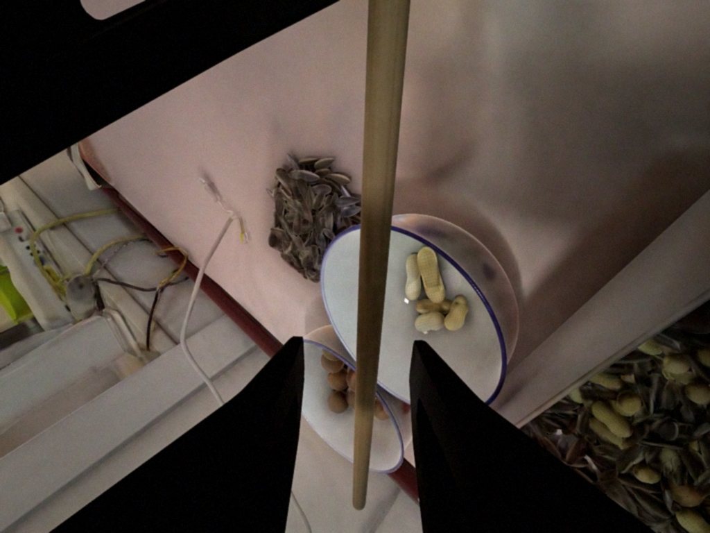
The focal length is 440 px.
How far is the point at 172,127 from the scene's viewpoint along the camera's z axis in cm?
47.6

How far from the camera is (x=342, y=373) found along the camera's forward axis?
42.7 centimetres

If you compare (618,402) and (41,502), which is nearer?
(618,402)

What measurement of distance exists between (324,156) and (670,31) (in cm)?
22.6

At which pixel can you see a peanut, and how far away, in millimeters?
(433, 277), 309 millimeters

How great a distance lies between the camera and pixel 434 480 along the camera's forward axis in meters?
0.097

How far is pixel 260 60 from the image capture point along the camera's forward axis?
13.63 inches

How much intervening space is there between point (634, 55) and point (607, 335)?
0.417 feet

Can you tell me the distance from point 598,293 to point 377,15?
229 millimetres

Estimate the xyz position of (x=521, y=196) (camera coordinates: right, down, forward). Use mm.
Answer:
(98, -41, 260)

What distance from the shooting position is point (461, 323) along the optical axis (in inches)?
12.19

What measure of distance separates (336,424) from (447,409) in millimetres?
381

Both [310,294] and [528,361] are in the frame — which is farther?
[310,294]

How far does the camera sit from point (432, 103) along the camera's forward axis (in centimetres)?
27.0

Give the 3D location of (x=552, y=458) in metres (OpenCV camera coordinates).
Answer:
(0.029, 0.028, 0.064)

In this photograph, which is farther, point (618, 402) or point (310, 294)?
point (310, 294)

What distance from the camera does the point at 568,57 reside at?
214 millimetres

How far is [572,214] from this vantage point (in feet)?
0.808

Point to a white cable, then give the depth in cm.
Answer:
(243,234), 46.3 cm
